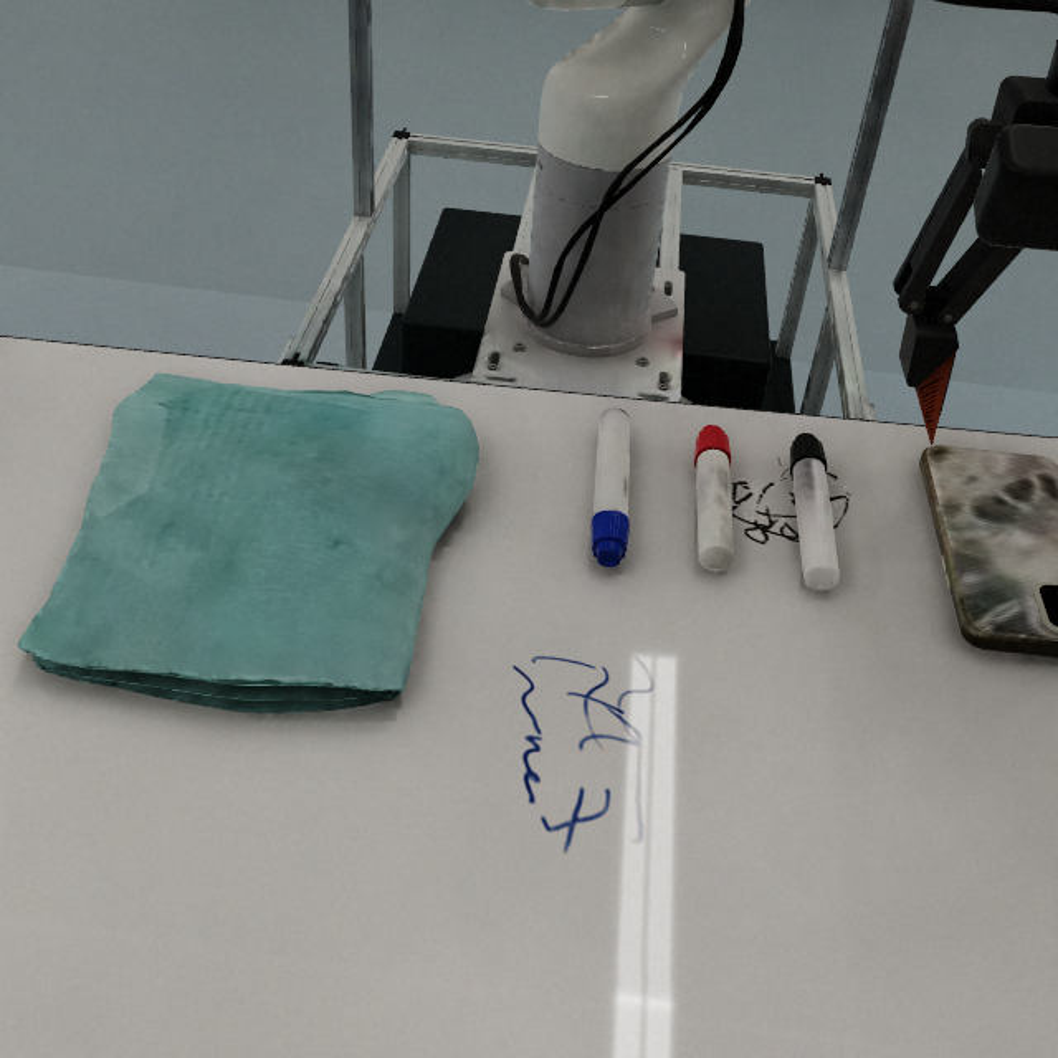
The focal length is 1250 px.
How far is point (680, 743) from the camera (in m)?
0.567
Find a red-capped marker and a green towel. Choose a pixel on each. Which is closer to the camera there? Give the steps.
Red-capped marker: at (719, 559), depth ≈ 65.1 cm
Green towel: at (313, 594), depth ≈ 57.9 cm
Compare the depths: 57.9 < 65.1
Closer to the camera: green towel
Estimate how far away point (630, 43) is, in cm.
104.2
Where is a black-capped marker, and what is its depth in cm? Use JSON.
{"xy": [814, 475], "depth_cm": 69.3}
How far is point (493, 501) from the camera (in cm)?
68.7
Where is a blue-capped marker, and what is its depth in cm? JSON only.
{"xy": [614, 498], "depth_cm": 66.5}
